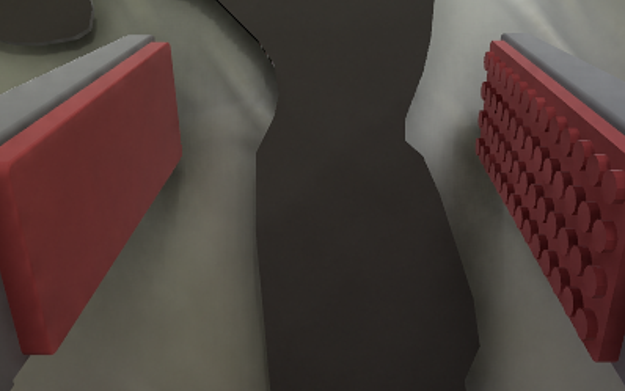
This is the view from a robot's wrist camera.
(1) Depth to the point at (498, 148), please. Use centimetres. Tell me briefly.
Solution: The point at (498, 148) has a depth from the camera of 9.3 cm.
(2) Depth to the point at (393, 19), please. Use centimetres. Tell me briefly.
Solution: The point at (393, 19) has a depth from the camera of 11.6 cm.
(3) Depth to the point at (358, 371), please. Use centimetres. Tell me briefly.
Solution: The point at (358, 371) has a depth from the camera of 10.4 cm.
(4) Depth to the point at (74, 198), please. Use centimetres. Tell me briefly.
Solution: The point at (74, 198) has a depth from the camera of 6.7 cm.
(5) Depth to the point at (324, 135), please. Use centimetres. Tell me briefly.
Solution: The point at (324, 135) has a depth from the camera of 11.1 cm.
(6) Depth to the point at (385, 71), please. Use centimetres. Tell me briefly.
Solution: The point at (385, 71) has a depth from the camera of 11.4 cm.
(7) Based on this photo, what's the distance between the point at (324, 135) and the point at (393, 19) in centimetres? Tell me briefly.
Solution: The point at (324, 135) and the point at (393, 19) sit about 2.7 cm from each other.
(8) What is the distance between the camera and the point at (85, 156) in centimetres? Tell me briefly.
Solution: Looking through the camera, the point at (85, 156) is about 6.9 cm away.
